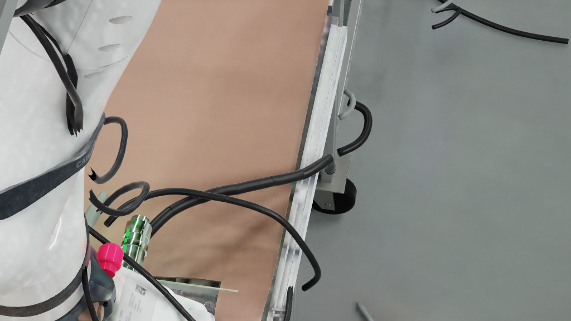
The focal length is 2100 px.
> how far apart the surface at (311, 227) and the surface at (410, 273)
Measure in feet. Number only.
0.5
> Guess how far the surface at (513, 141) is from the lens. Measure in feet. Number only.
9.6
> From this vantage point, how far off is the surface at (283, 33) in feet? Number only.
6.8
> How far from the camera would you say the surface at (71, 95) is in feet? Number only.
4.5
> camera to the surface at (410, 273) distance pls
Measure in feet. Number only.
9.2
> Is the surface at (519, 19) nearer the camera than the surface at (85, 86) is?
no
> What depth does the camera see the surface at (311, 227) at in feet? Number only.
9.3
